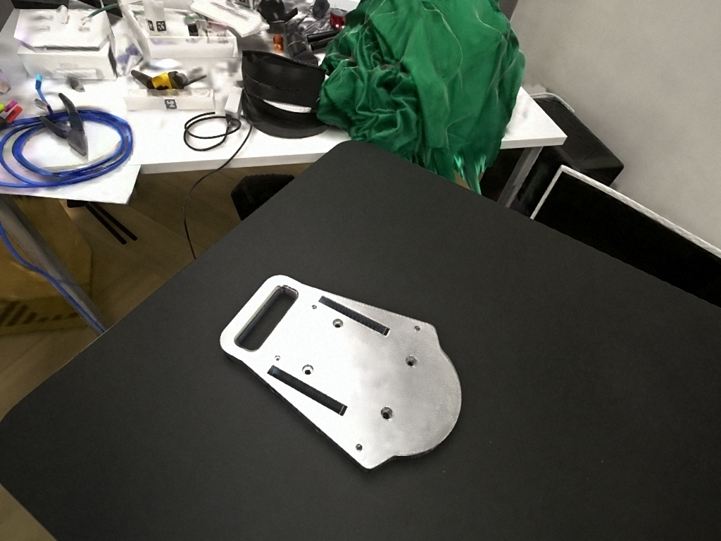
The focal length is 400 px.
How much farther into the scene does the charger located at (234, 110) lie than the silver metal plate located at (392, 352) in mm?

298 mm

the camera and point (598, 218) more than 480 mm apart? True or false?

true

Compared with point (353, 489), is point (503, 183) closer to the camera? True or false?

false

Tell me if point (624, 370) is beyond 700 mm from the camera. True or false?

false

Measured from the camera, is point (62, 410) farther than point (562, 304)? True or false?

false

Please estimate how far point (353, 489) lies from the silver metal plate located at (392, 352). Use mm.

151 mm

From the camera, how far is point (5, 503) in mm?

976 mm

